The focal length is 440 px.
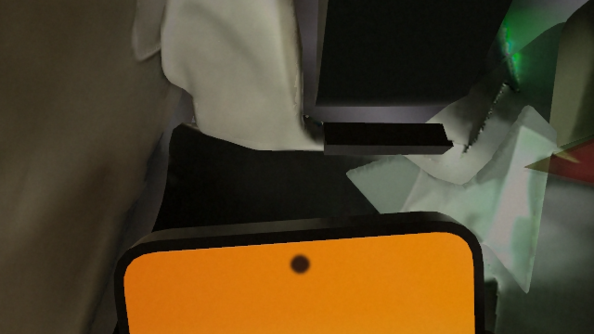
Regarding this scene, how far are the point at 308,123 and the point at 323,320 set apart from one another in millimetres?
107

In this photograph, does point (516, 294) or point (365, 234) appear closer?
point (365, 234)

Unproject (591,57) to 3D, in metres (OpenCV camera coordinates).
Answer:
(0.105, -0.039, 0.155)

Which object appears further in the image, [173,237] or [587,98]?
[587,98]

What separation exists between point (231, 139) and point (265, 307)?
0.318ft

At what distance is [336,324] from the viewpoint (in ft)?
0.31

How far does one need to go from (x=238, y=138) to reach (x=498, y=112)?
0.11 m

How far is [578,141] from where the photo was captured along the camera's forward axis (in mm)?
154

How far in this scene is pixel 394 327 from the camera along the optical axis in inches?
3.73

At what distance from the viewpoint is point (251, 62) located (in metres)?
0.17

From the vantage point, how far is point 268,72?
167mm

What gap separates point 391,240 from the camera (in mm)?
92

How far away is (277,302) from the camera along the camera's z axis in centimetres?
9.4

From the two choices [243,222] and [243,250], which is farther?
[243,222]

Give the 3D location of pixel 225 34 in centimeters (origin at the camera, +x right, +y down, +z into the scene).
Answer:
(-2.7, -5.0, 16.4)

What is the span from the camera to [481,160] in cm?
18.5

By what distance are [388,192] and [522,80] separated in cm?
8.1
